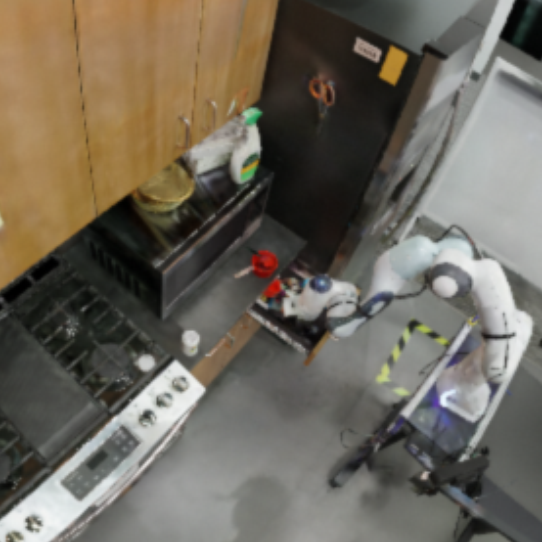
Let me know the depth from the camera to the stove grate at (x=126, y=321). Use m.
approximately 1.38 m
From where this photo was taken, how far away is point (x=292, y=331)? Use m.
approximately 1.65 m
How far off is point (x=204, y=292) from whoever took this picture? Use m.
approximately 1.59 m
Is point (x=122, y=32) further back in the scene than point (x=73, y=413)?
no
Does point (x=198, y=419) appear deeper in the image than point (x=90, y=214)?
yes
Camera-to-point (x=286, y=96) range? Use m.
approximately 1.39 m
